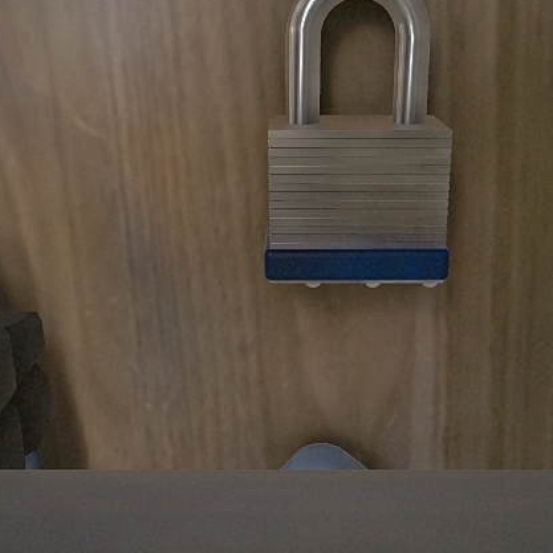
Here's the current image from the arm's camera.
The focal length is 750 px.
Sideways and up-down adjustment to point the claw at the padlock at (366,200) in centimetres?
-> right: 1 centimetre, then up: 0 centimetres
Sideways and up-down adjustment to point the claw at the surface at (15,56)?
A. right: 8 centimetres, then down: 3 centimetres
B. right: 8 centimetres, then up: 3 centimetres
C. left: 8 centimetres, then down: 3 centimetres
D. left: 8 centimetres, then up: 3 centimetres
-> D.
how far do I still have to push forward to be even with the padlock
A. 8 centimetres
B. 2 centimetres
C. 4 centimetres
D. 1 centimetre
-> A.
